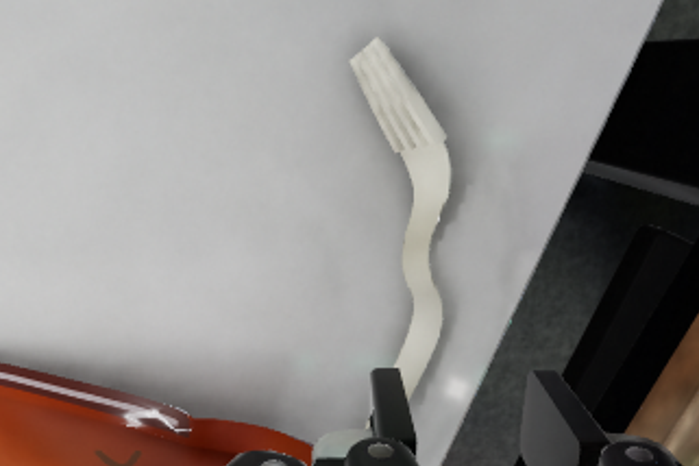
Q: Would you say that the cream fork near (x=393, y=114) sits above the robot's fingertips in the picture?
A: yes
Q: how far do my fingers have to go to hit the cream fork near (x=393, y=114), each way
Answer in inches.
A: left: 0.5in, up: 2.5in and forward: 2.3in
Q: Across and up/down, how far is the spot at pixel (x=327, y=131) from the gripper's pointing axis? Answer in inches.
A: left: 1.2in and up: 2.3in
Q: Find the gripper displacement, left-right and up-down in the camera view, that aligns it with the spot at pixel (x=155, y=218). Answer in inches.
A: left: 3.2in and up: 1.3in
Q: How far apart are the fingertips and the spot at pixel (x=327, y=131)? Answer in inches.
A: approximately 3.6in
